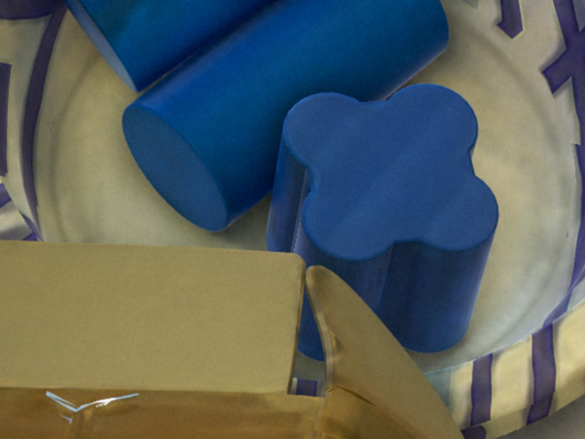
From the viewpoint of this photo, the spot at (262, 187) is 69 cm away.
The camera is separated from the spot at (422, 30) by 70 cm.
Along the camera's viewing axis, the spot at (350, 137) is 67 cm out.
